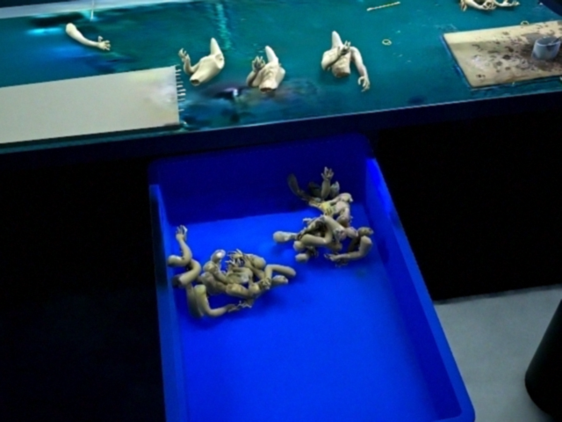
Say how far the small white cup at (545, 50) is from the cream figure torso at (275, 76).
1.5 ft

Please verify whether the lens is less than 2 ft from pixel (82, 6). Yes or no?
No

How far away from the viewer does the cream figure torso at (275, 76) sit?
3.8 ft

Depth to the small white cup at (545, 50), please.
3.9 ft

